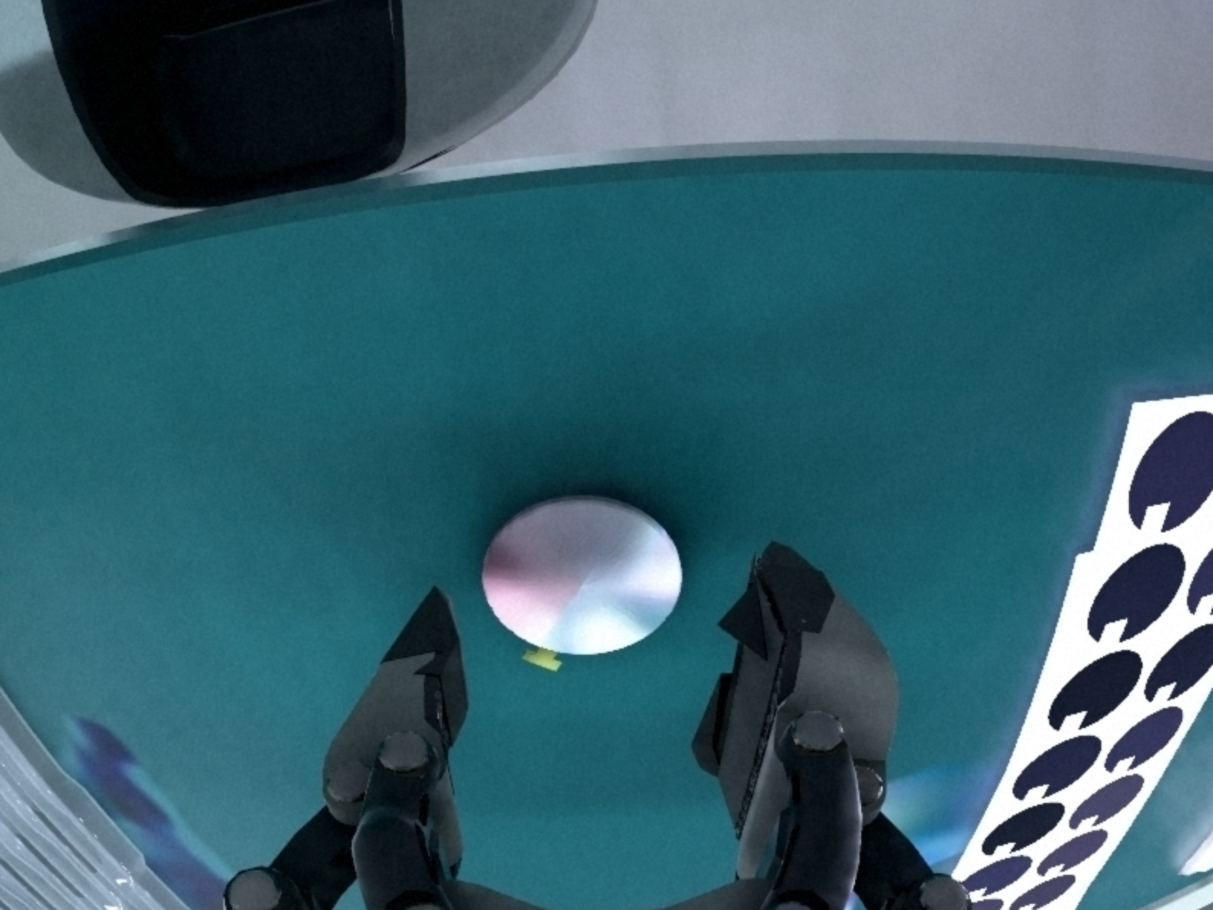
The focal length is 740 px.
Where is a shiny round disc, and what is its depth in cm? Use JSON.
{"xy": [549, 594], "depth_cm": 16.6}
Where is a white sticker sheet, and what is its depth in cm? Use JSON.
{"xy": [1042, 822], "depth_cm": 22.5}
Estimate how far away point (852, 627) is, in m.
0.109
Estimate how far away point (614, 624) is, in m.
0.171
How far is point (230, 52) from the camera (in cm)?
55.7
